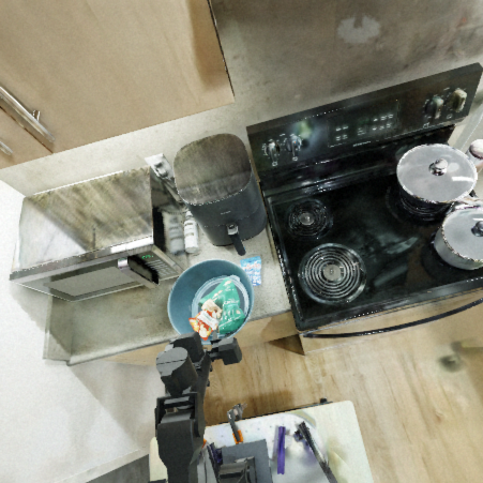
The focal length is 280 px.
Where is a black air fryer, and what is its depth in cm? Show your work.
Location: (211, 186)
Edges: (201, 138), (229, 222)
Apparent size = √((229 − 201)² + (222 − 138)²) = 89 px
Actual size ≈ 29.9 cm
Depth = focal length × actual size ÷ apparent size = 280 × 29.9 ÷ 89 = 94.1 cm
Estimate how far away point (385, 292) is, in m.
0.939
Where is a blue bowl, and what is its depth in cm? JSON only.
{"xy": [194, 275], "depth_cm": 101.4}
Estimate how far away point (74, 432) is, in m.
1.011
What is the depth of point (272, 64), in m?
0.814
